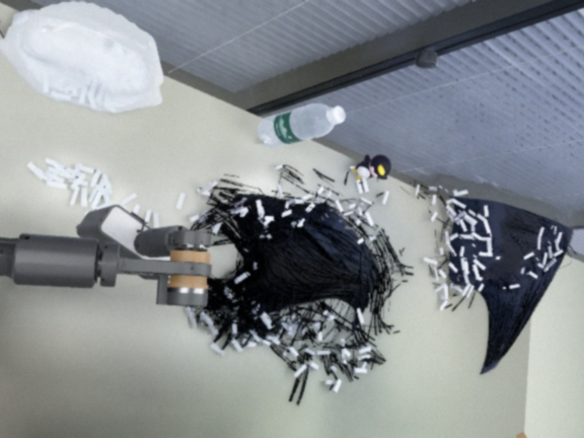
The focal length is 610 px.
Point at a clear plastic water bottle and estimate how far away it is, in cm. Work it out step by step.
Pixel: (293, 123)
Edge pixels: (290, 110), (300, 141)
Span in pixels = √((300 − 290)² + (141 − 110)²) = 33 px
Physical span ≈ 6.4 cm
Depth = focal length × physical span ÷ span in pixels = 610 × 6.4 ÷ 33 = 118.3 cm
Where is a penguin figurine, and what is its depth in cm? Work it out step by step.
Pixel: (365, 168)
Edge pixels: (359, 166), (392, 166)
Span in pixels = 392 − 359 = 33 px
Physical span ≈ 8.1 cm
Depth = focal length × physical span ÷ span in pixels = 610 × 8.1 ÷ 33 = 149.7 cm
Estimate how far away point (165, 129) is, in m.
1.14
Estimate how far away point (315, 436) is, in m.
1.33
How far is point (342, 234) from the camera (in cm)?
135.0
